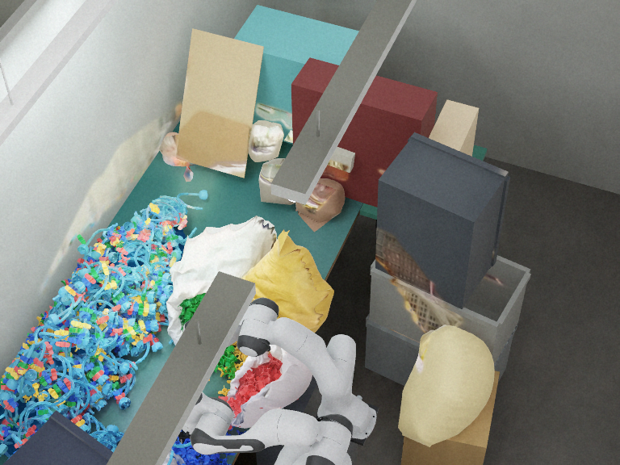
Operator: I need the actual distance from pixel (310, 279) to the filled sack at (440, 385), not the on-screen one.
Robot: ~0.7 m
Operator: I need the actual distance from pixel (291, 307) to pixel (449, 406), not the on-screen one.
Robot: ~0.8 m
Operator: I need the actual distance from pixel (536, 340) to pixel (550, 441), not the on-screen one.
Robot: ~0.6 m
Operator: I need the actual distance from pixel (341, 356) to pixel (163, 340), not the on-screen one.
Robot: ~1.0 m
Operator: Give the depth of pixel (449, 406) relative to the camera.
Robot: ~4.7 m
Operator: What's the range from the camera to the filled sack at (440, 385)?
Robot: ~4.7 m
Operator: Where along the depth axis is pixel (536, 340), counting from the camera?
Robot: ~5.6 m
